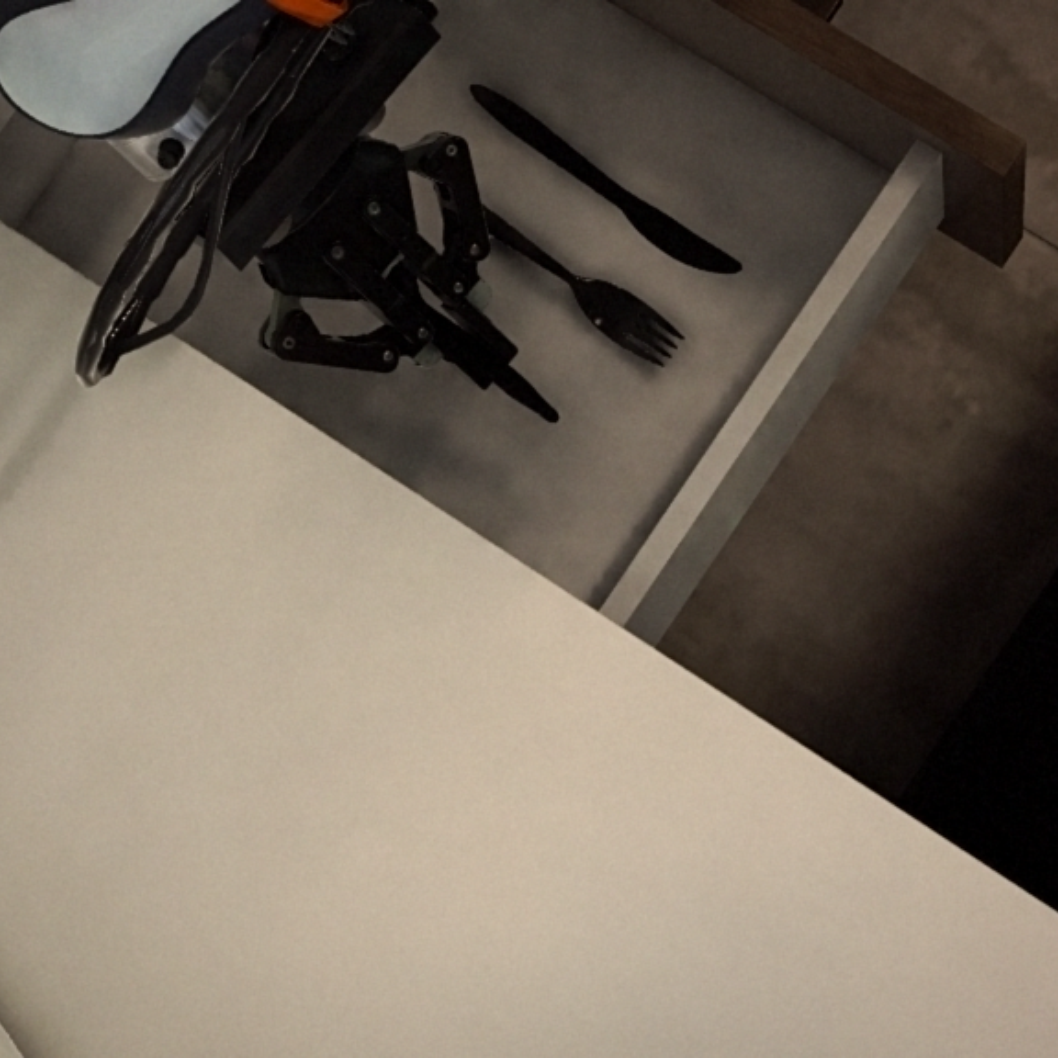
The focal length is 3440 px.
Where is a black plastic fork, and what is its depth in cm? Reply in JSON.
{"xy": [597, 307], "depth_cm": 163.8}
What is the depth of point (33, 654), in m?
1.491
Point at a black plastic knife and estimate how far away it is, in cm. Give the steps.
Location: (544, 140)
Endpoints: (470, 92), (724, 273)
Size in pixels = sqrt((724 - 470)^2 + (273 - 92)^2) = 312 px
Actual size: about 15.4 cm
Distance = focal length * actual size / size in pixels = 3440 * 15.4 / 312 = 169.8 cm
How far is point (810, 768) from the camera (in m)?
1.439
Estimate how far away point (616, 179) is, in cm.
165.4
